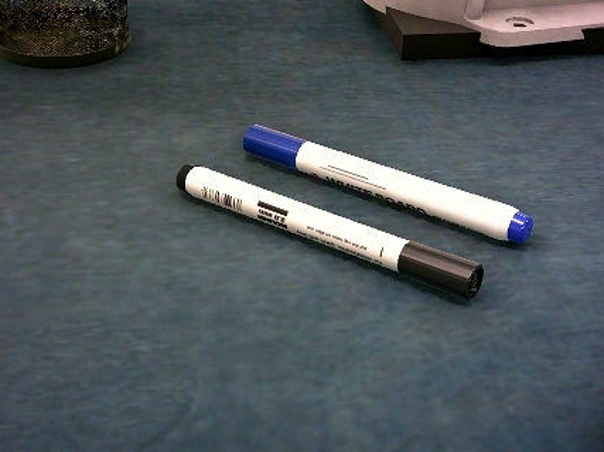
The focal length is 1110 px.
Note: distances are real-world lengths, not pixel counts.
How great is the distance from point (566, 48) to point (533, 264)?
24.2 centimetres

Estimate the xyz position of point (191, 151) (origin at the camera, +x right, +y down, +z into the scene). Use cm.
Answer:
(-5.5, -3.7, 55.6)

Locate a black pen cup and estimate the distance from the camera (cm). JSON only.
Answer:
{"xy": [36, 45], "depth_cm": 66.1}

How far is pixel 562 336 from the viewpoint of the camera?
42.9 centimetres

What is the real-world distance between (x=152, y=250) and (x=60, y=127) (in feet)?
0.44

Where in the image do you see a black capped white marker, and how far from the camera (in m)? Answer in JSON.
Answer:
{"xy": [300, 221], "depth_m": 0.478}

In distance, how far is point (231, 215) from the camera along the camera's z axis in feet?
1.65

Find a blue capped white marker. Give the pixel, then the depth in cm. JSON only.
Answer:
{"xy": [343, 171], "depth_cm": 51.8}

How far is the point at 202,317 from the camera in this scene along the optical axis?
0.43 meters

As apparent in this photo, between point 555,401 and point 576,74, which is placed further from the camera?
point 576,74

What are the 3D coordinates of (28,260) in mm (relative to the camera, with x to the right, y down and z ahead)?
(-115, 15, 466)

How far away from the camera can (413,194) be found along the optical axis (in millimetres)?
500

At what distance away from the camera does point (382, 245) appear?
1.506 ft

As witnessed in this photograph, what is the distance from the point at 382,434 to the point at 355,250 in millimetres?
107

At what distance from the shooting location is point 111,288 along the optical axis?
0.45 m

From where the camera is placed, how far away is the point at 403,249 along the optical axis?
455 millimetres

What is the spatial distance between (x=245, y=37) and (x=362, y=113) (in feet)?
0.42

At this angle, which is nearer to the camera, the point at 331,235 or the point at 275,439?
the point at 275,439

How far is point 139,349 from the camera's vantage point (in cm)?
41.5

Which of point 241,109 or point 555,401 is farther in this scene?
point 241,109
